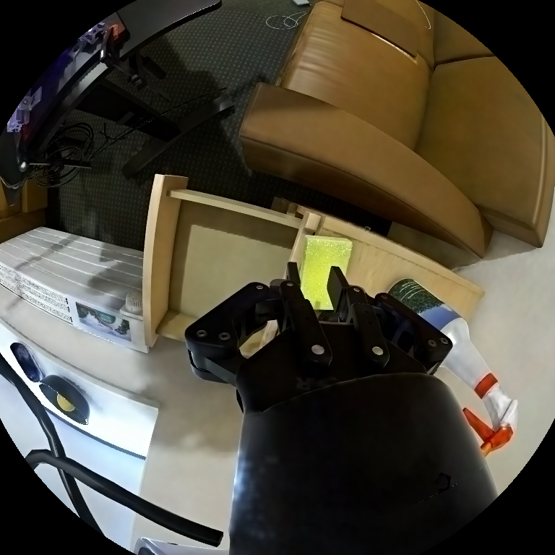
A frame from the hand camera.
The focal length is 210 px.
> So how far away from us is the dark bowl at [68, 390] in this picture (centimetres)? A rough figure will do.
About 30 cm.
> So how far away from us is the surface at [80, 165] in this picture (centimetres)? A rough figure will do.
About 31 cm.
> So how far away from us is the surface at [141, 276] in this picture (centimetres)? A rough figure will do.
About 66 cm.
> So how far away from us is the colourful label at [104, 320] in this picture (centimetres)? A rough figure will do.
About 46 cm.
> So how far away from us is the surface at [222, 129] in this picture (centimetres)? A rough figure will do.
About 79 cm.
> So how far away from us is the surface at [340, 377] in this picture (centimetres)? A rough figure will do.
About 7 cm.
